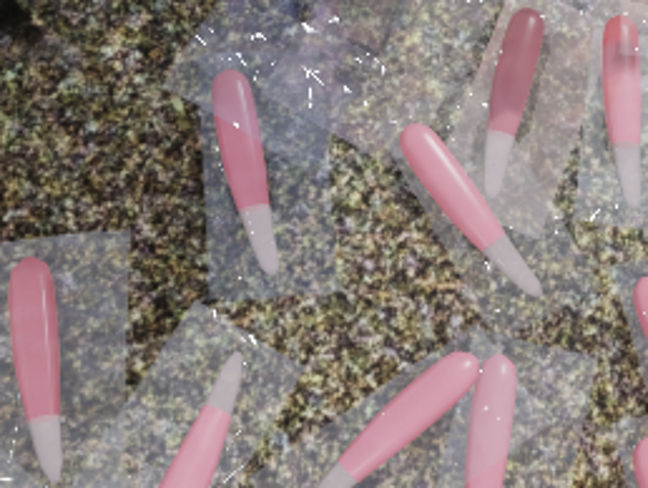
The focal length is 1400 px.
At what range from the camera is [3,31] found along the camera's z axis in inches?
26.04

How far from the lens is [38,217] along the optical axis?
0.638m

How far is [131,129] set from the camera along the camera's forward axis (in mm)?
652

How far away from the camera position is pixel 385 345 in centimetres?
63.2

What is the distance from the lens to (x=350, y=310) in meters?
0.635

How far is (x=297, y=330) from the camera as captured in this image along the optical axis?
2.070 ft

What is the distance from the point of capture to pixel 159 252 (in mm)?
637
